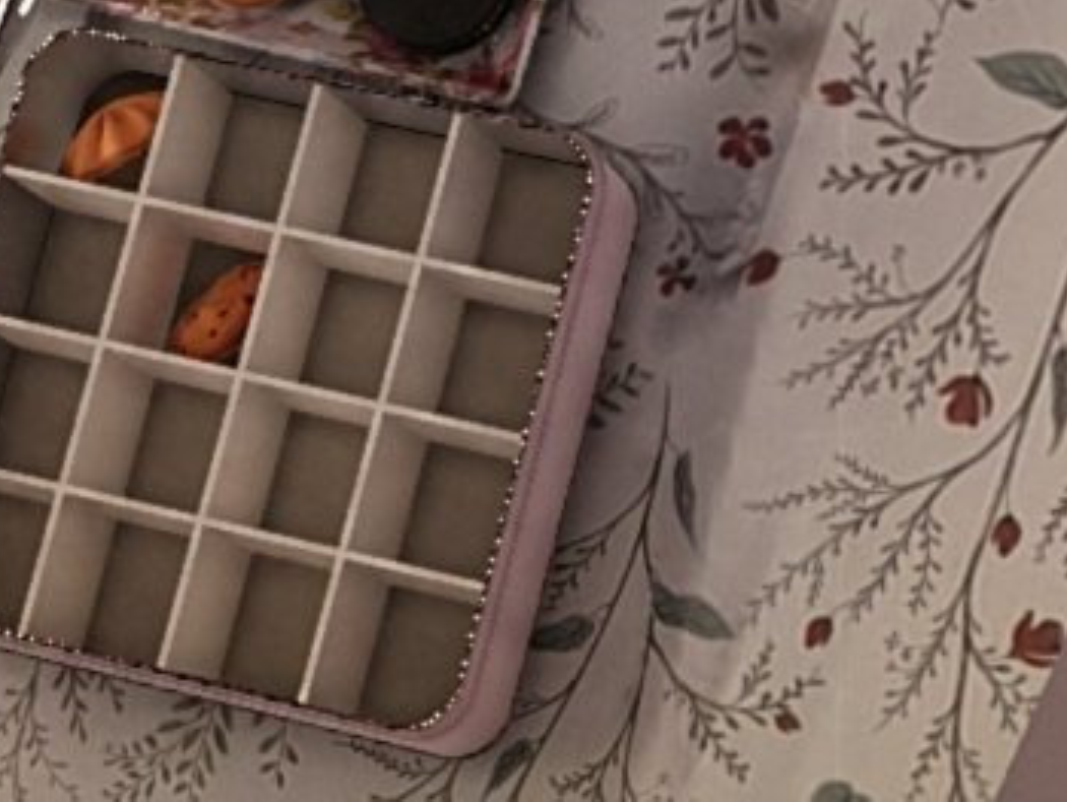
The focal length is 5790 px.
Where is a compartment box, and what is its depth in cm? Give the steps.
Pixel: (120, 535)
Edges: (185, 695), (344, 82)
Apparent span = sqrt((344 - 185)**2 + (695 - 82)**2) = 633 px
True span ~ 19.1 cm
Distance from the camera = focal length * true span / apparent span = 5790 * 19.1 / 633 = 174.7 cm
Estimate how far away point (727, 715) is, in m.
1.696
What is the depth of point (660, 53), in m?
1.746
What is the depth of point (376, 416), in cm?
168.8
